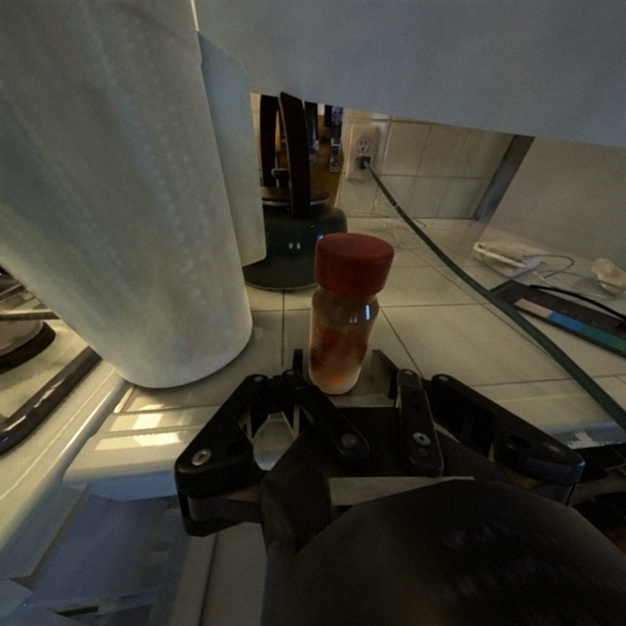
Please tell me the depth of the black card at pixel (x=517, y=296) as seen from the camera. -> It's 276 mm away.
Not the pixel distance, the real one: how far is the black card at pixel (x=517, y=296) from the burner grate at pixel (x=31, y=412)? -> That's roughly 513 mm.
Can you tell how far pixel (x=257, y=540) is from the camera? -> Depth: 216 mm.
